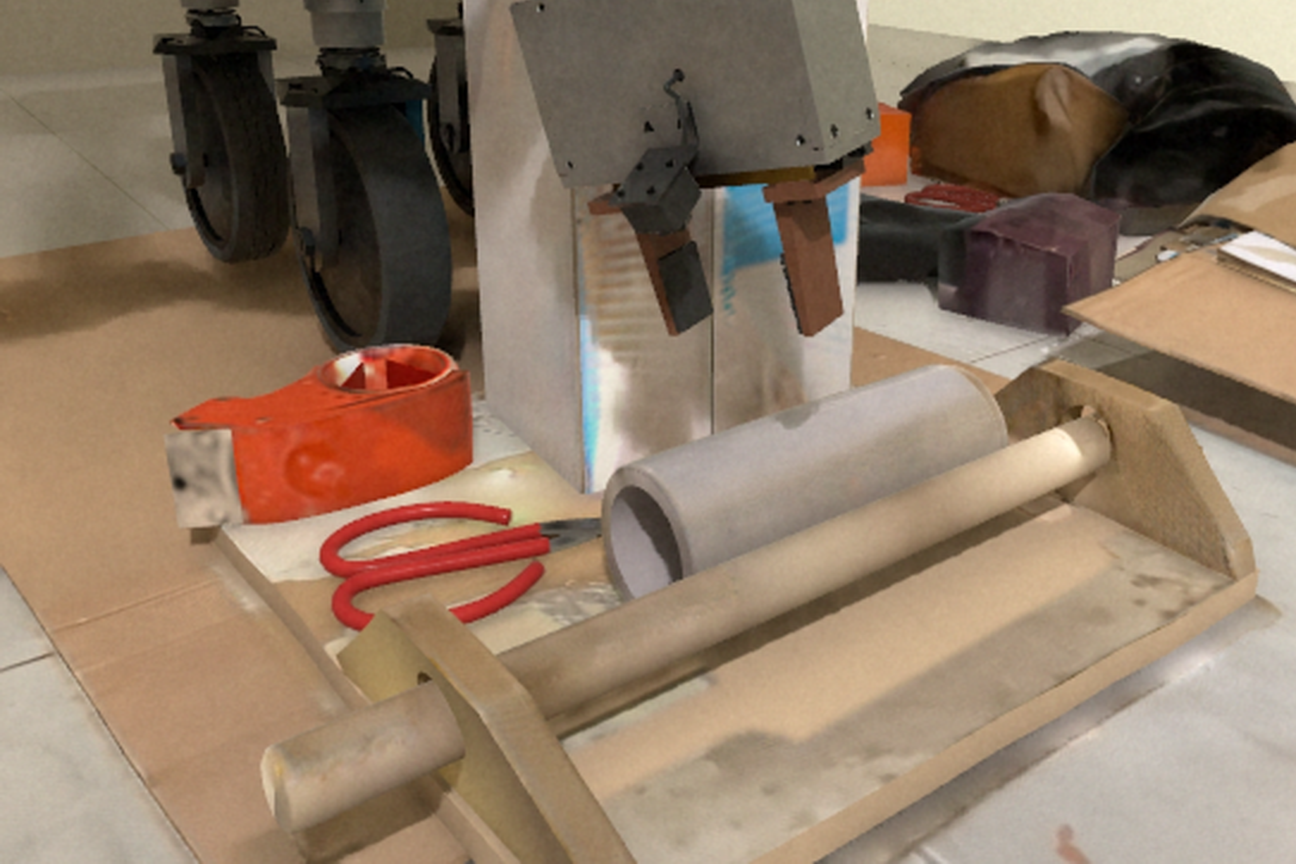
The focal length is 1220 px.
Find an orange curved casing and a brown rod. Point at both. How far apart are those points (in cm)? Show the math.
Orange curved casing: at (289, 454), depth ≈ 64.1 cm
Brown rod: at (636, 640), depth ≈ 47.5 cm
Offset in the image plane ≈ 20.5 cm
Depth offset = 64.1 − 47.5 = 16.6 cm
Straight-line distance = √(offset in the image plane² + depth offset²) = √(20.5² + 16.6²) = 26.4 cm
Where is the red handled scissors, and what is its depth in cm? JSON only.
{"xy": [416, 564], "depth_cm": 59.9}
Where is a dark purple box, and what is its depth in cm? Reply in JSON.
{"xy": [1044, 256], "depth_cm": 98.6}
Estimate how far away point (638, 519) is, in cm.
58.7
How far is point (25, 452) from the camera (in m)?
0.764
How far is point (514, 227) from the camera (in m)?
0.706
